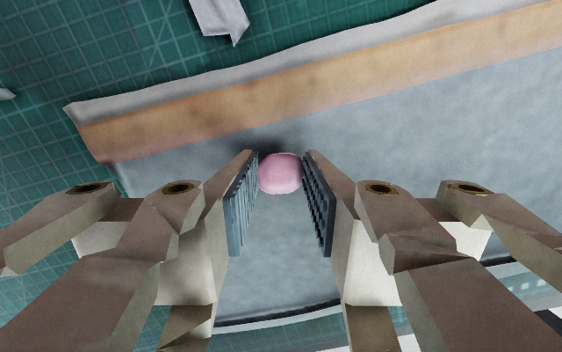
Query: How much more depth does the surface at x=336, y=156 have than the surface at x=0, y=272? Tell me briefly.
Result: The surface at x=336, y=156 sits 9.8 centimeters further back.
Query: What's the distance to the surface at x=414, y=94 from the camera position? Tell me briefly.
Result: Depth: 11.1 centimeters.
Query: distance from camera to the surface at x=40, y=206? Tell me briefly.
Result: It's about 3.4 centimeters away.
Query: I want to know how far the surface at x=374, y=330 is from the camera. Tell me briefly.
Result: It's roughly 4.0 centimeters from the lens.
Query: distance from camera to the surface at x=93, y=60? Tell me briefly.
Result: I'd say 10.5 centimeters.
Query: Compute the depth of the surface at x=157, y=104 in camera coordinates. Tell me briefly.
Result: Maybe 10.5 centimeters.
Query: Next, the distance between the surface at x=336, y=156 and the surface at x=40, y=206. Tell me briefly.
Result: Roughly 11.7 centimeters in a straight line.
